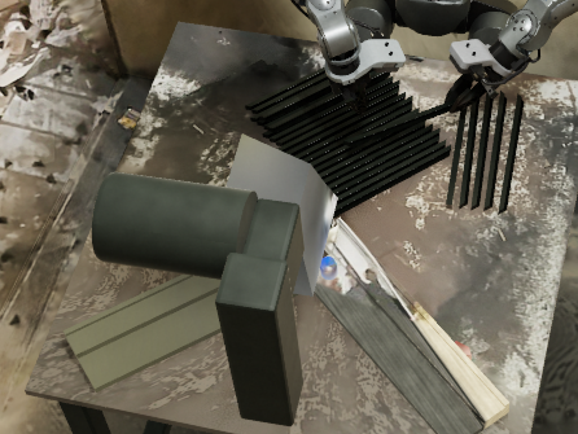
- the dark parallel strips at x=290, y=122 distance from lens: 2.33 metres
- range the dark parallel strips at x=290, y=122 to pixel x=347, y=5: 0.35 metres
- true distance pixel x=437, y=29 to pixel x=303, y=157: 0.42 metres
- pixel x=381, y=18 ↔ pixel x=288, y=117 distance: 0.33 metres
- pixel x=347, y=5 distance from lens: 2.57 metres
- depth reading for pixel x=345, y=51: 2.09 metres
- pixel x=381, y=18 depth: 2.54 metres
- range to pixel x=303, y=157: 2.30 metres
